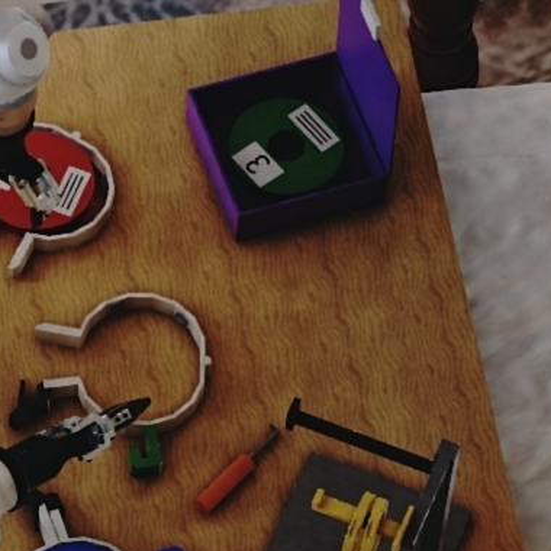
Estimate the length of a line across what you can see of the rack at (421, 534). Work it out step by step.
Actual size ≈ 18.1 cm
Opposite edges: (291, 495), (459, 542)
Apparent size = sqrt((459 - 291)^2 + (542 - 495)^2) = 174 px
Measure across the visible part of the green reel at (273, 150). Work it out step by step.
Actual size ≈ 12.8 cm
Opposite edges: (228, 162), (342, 133)
Apparent size = sqrt((342 - 228)^2 + (162 - 133)^2) = 118 px
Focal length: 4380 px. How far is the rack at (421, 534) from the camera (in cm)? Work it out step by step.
Depth = focal length * actual size / apparent size = 4380 * 18.1 / 174 = 455.6 cm
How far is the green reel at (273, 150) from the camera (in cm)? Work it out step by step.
Depth = focal length * actual size / apparent size = 4380 * 12.8 / 118 = 475.1 cm
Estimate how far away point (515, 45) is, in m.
5.70
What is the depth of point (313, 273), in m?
4.73
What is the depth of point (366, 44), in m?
4.67
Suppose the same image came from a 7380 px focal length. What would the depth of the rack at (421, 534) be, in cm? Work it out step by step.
Depth = focal length * actual size / apparent size = 7380 * 18.1 / 174 = 767.7 cm
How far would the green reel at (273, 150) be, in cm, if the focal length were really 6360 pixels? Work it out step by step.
Depth = focal length * actual size / apparent size = 6360 * 12.8 / 118 = 689.9 cm
